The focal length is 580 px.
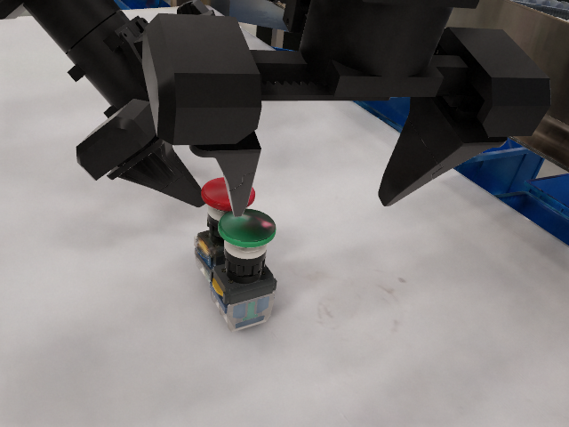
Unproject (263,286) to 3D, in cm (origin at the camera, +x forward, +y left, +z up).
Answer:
(40.7, 1.5, -5.1)

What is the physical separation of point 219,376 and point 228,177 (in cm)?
17.6

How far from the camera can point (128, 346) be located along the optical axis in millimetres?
399

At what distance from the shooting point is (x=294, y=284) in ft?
1.54

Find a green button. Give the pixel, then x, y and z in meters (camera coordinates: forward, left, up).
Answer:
(245, 245), at (0.375, 0.025, -0.020)

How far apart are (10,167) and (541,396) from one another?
501 mm

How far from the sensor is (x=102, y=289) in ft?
1.45

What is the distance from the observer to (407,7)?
215 mm

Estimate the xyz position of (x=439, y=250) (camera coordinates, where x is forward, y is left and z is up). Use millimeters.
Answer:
(526, -140, -33)

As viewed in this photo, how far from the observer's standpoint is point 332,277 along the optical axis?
0.48 metres

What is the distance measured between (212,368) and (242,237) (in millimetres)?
92

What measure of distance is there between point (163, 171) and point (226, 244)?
0.10 metres

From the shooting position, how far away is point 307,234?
52.5 centimetres

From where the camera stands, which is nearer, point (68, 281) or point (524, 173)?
point (68, 281)

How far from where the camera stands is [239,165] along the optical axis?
0.830 feet

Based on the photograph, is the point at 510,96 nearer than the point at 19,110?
Yes

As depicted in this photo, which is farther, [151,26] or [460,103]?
[460,103]

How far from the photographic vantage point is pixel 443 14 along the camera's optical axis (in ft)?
0.74
